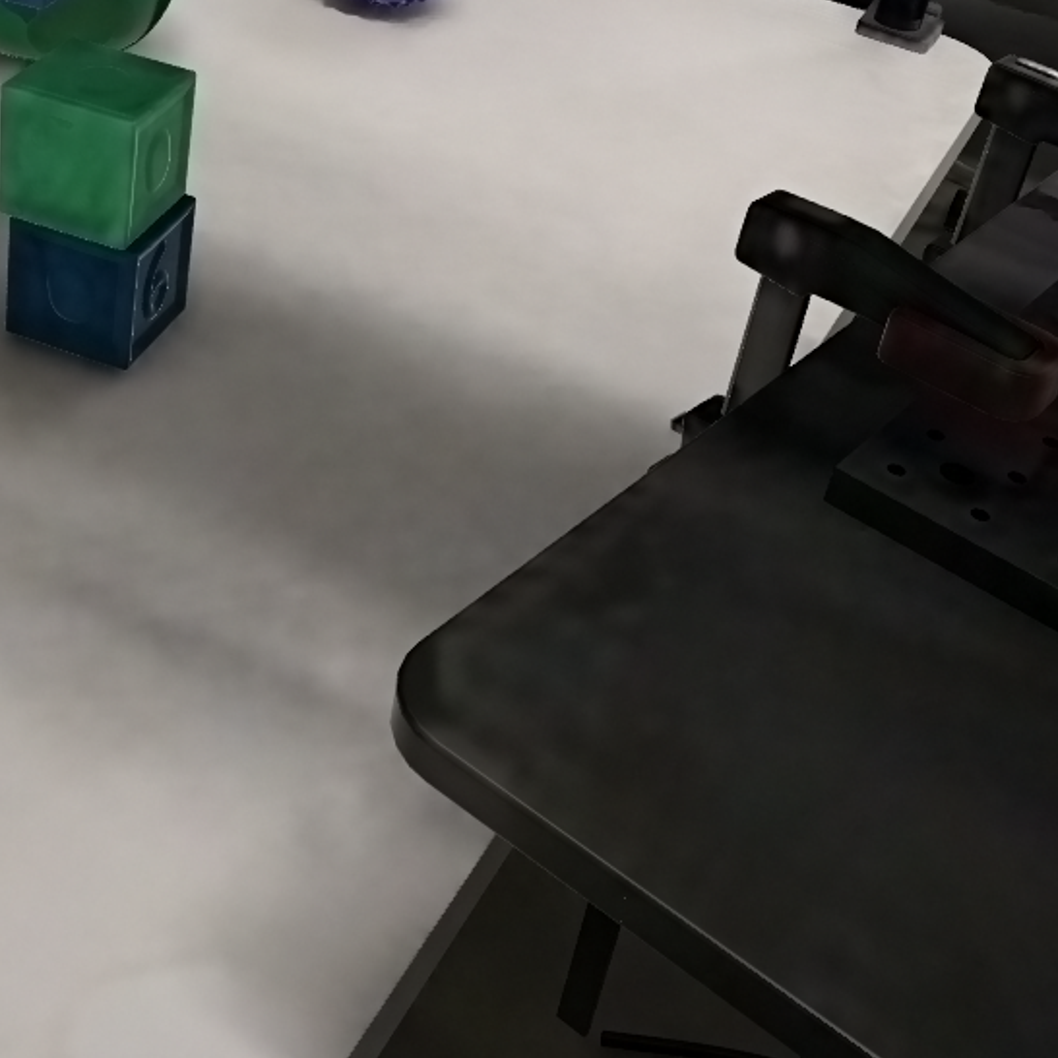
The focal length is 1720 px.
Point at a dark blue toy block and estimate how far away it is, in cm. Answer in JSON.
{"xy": [55, 293], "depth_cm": 65.9}
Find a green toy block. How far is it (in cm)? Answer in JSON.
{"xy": [80, 150], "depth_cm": 62.2}
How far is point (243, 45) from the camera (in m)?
0.94
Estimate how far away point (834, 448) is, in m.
0.50
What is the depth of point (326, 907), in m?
0.47
